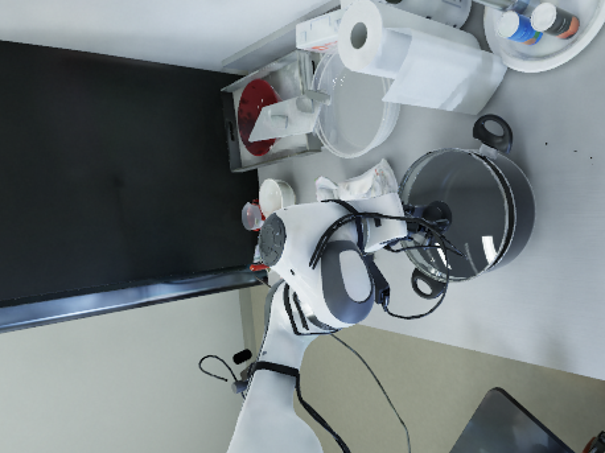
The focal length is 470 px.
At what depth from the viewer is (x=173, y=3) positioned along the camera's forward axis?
108.2 cm

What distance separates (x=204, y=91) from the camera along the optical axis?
5.181ft

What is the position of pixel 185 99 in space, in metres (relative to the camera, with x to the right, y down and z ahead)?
(-0.364, -0.398, 1.542)

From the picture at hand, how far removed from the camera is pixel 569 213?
792 mm

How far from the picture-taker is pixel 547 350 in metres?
0.85

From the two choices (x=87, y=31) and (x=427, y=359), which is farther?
(x=427, y=359)

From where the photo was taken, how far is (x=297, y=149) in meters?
1.34

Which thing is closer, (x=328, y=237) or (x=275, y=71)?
(x=328, y=237)

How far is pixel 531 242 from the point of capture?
854mm

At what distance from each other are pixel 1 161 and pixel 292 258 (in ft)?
3.33

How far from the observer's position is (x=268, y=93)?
1399 mm

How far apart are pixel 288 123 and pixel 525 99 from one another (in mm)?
611

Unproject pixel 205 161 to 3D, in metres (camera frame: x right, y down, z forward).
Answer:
(-0.313, -0.209, 1.579)

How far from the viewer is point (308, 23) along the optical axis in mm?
1125

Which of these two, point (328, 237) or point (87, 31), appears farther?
point (87, 31)

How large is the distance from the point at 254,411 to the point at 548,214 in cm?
63.1

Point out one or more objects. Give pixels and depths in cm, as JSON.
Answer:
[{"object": "shaker", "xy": [547, 20], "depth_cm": 71.4}, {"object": "white paper towel roll", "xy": [433, 56], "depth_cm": 74.2}]

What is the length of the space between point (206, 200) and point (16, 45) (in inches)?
24.59
